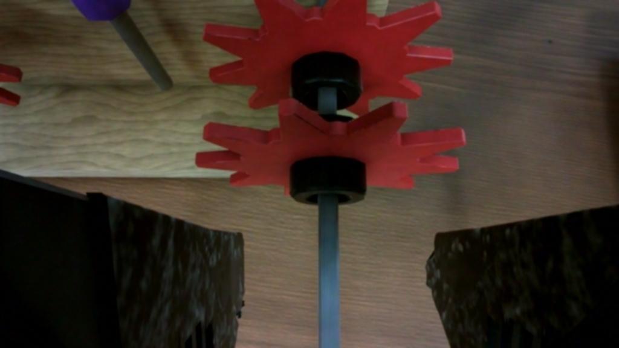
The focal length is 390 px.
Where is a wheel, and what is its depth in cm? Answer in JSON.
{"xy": [318, 145], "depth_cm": 10.6}
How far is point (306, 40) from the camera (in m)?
0.119
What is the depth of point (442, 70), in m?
0.215
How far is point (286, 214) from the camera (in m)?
0.193
